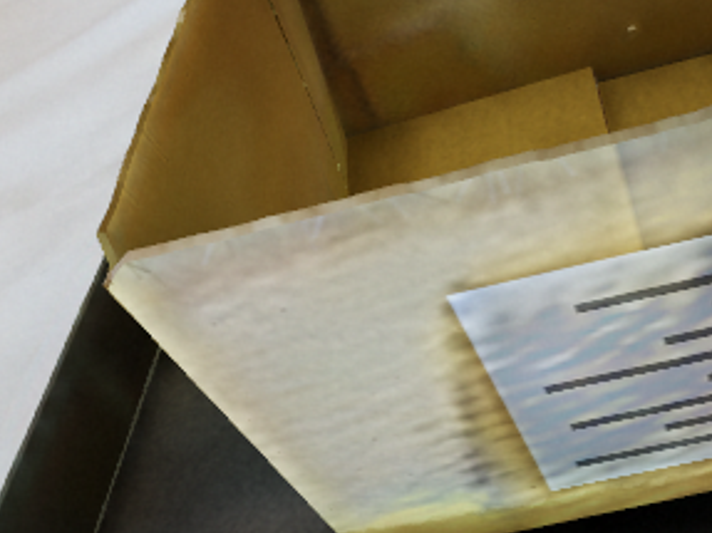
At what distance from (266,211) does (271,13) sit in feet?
0.20

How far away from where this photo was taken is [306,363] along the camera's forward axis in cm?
14.3

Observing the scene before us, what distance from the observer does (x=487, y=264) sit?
0.414 feet

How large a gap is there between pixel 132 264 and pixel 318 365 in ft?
0.11

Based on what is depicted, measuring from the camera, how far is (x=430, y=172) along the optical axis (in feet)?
0.83

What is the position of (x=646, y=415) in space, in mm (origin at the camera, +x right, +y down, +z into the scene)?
(52, 27, 149)

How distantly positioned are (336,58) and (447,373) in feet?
0.48

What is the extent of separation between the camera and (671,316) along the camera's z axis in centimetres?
13.1

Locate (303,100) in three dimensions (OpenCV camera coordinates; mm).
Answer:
(-12, -43, 236)

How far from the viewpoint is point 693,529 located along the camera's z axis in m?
0.18

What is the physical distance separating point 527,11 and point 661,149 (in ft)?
0.50

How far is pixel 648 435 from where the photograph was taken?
15.3cm

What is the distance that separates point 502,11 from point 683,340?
0.14m

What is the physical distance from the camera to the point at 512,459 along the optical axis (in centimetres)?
16.0

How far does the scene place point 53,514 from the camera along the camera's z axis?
8.84 inches

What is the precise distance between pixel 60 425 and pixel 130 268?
0.378 ft

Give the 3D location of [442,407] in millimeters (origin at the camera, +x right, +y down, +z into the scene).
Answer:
(15, 24, 150)

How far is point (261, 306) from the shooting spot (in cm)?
13.5
